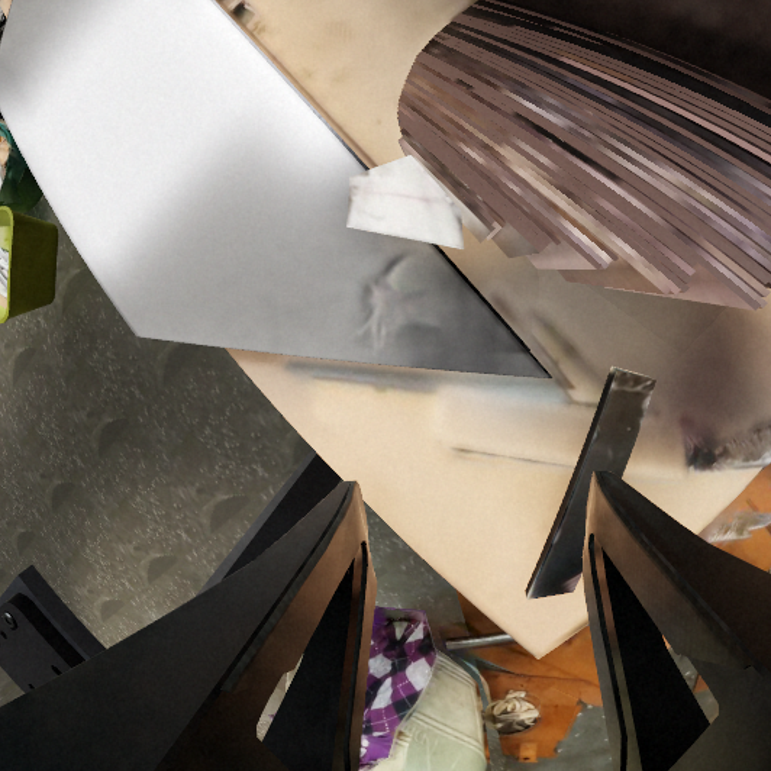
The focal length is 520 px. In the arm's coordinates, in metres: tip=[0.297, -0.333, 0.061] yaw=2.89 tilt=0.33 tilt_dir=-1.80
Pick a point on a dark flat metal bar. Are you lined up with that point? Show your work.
Dark flat metal bar: at (623, 406)
Where the gripper would land: (468, 415)
Gap right in the image ~ 0.048 m
Gap up in the image ~ 0.002 m
Image right, in the arm's axes = (cos(yaw), sin(yaw)) = (cos(2.89), sin(2.89)) = (-0.969, 0.249)
Image up, in the arm's axes = (-sin(yaw), cos(yaw)) = (-0.249, -0.969)
Move = gap right * image right + gap up * image up = 0.048 * (-0.969, 0.249) + 0.002 * (-0.249, -0.969) = (-0.047, 0.010) m
Goal = tip + move = (0.297, -0.333) + (-0.047, 0.010) = (0.250, -0.323) m
Distance to move = sqrt((-0.047)**2 + 0.010**2) = 0.048 m
Lined up (within 0.02 m)? 0.048 >= 0.02, so no
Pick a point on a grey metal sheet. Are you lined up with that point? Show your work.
Grey metal sheet: at (257, 263)
Where the gripper would land: (468, 415)
Gap right in the image ~ -0.060 m
Gap up in the image ~ 0.051 m
Image right, in the arm's axes = (cos(yaw), sin(yaw)) = (cos(2.89), sin(2.89)) = (-0.969, 0.249)
Image up, in the arm's axes = (-sin(yaw), cos(yaw)) = (-0.249, -0.969)
Move = gap right * image right + gap up * image up = -0.060 * (-0.969, 0.249) + 0.051 * (-0.249, -0.969) = (0.045, -0.064) m
Goal = tip + move = (0.297, -0.333) + (0.045, -0.064) = (0.342, -0.397) m
Distance to move = sqrt(0.045**2 + (-0.064)**2) = 0.078 m
Lined up (within 0.02 m)? 0.078 >= 0.02, so no
